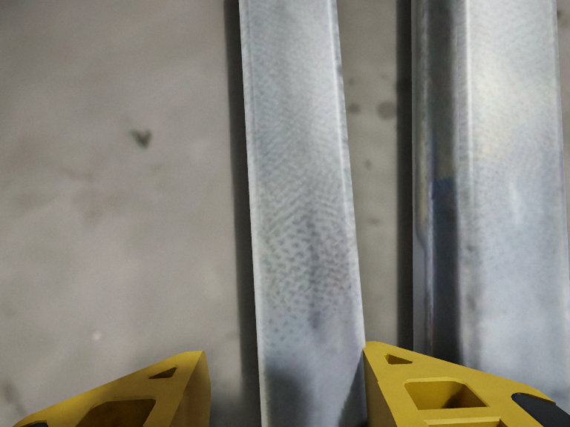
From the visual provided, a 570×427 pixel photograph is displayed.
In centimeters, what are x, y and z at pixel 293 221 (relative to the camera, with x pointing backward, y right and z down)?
(-8.9, 0.2, 0.2)

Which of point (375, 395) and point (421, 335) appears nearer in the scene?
point (375, 395)

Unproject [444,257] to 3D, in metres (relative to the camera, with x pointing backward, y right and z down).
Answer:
(-0.091, 0.037, 0.010)

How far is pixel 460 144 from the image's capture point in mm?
89

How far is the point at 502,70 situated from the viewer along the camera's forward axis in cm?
8.9

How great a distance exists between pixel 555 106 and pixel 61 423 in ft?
0.373

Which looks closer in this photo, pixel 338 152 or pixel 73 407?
pixel 73 407

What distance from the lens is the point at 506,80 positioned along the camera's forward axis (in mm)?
89

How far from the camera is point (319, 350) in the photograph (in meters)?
0.085

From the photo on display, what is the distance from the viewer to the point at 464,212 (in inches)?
3.41

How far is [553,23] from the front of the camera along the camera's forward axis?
91 millimetres

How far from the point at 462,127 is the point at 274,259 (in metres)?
0.051

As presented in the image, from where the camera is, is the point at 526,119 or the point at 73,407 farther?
the point at 526,119

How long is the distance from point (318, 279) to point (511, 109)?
0.057 metres

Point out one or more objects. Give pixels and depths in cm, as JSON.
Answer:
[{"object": "narrow silver tube", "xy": [315, 303], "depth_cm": 8.7}]

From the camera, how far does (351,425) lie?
8.3 cm

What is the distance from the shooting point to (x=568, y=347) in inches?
3.27

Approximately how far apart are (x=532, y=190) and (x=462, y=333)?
0.113 ft
